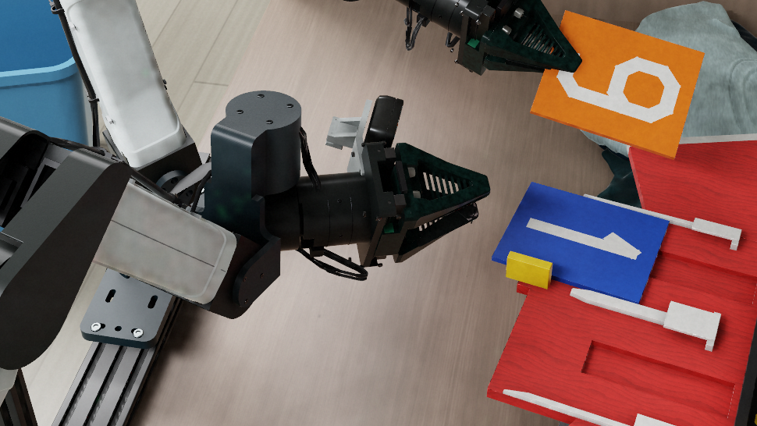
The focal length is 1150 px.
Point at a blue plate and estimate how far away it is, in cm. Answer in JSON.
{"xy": [614, 248], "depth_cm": 96.8}
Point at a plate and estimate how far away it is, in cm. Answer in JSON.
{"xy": [652, 104], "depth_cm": 97.5}
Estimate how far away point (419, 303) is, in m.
1.087
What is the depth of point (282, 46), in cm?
143.3
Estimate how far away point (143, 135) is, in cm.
96.3
